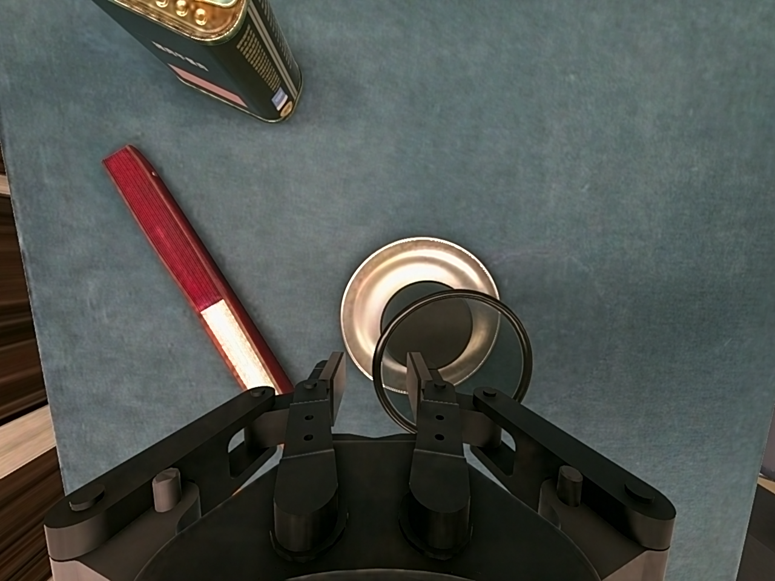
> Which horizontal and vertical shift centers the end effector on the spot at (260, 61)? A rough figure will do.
left 7 centimeters, up 18 centimeters
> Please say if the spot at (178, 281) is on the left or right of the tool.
left
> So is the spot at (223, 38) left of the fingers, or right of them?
left
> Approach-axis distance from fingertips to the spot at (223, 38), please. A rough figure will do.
approx. 1 centimeter
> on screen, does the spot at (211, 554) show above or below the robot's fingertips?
below
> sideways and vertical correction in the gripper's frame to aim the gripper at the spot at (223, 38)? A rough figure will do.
left 8 centimeters, up 17 centimeters
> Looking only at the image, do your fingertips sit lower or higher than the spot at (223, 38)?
lower
